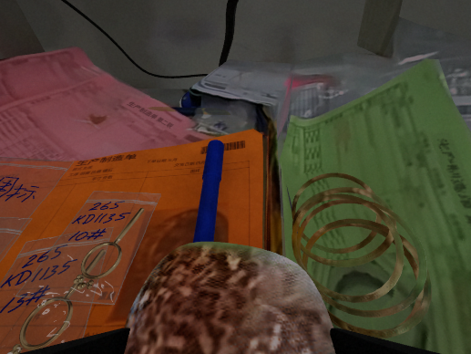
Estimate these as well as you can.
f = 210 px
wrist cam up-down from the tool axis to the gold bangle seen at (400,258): 0.7 inches up.
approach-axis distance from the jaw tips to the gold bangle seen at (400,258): 1.6 inches.
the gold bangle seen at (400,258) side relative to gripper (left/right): Right.
